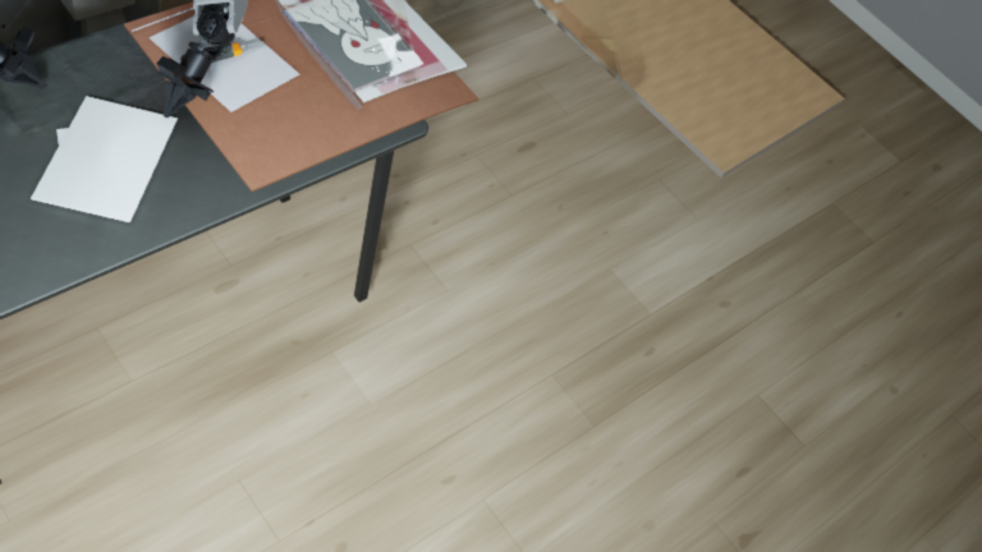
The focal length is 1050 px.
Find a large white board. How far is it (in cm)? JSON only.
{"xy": [88, 152], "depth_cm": 220.7}
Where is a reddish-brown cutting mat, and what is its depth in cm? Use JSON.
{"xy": [310, 136], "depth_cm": 235.6}
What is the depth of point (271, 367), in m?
2.804
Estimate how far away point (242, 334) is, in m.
2.844
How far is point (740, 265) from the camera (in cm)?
333.9
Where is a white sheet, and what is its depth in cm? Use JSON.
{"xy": [233, 93], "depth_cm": 237.9}
